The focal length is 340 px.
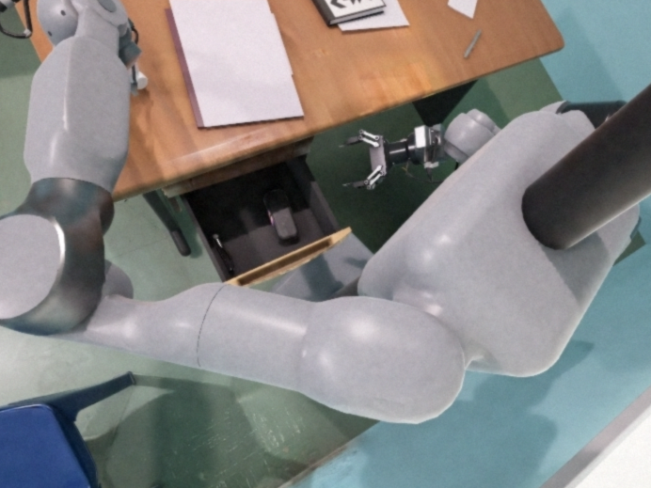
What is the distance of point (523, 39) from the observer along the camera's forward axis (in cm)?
107.2

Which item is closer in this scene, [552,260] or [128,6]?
[552,260]

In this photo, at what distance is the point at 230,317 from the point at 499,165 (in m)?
0.306

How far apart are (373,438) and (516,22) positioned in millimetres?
1499

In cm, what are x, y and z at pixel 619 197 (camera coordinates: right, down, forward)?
(23.3, -3.6, 25.4)

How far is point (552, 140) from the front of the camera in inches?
14.26

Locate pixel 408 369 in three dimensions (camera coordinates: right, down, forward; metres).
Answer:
(0.070, 0.105, 0.271)

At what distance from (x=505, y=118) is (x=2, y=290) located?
7.316ft

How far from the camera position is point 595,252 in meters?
0.332

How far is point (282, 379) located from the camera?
12.19 inches

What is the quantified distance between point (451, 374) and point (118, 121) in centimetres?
45.2

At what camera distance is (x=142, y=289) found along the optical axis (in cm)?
134.7

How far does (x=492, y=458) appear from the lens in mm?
762

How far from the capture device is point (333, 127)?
86.8cm

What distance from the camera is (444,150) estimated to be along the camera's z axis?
0.725 metres

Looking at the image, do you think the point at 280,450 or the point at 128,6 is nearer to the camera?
the point at 128,6

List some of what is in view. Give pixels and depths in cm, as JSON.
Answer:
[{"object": "black glasses case", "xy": [274, 205], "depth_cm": 99.2}, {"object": "white rectangular stationery", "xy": [222, 42], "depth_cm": 84.2}]

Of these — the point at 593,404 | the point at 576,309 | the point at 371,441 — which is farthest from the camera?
the point at 371,441
